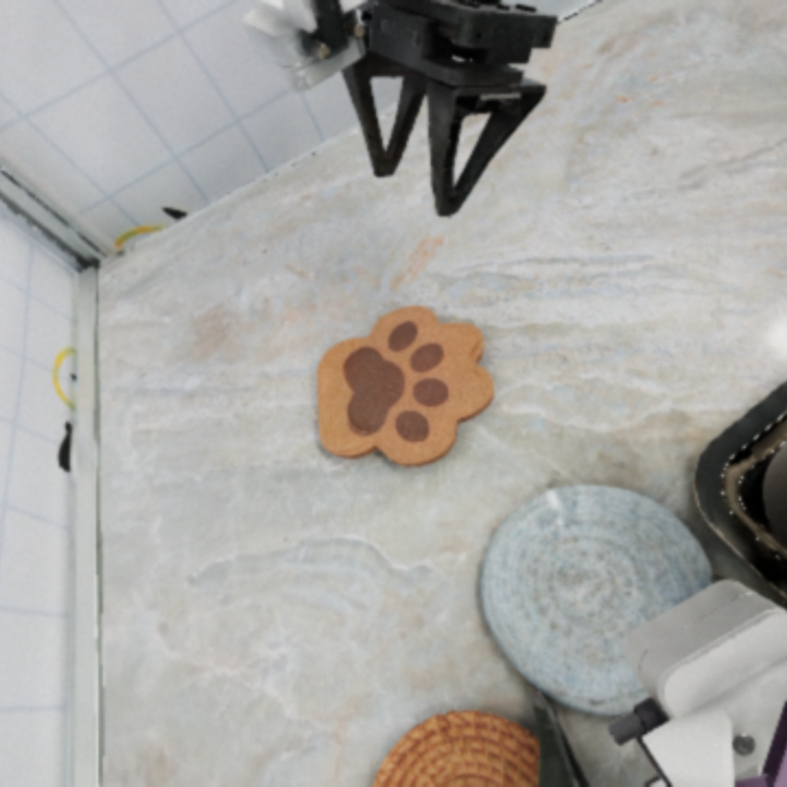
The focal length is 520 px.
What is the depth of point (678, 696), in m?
0.134
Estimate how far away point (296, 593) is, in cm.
31.6
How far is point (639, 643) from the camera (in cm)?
15.1
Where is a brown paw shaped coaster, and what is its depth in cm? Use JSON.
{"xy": [429, 359], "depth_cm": 35.0}
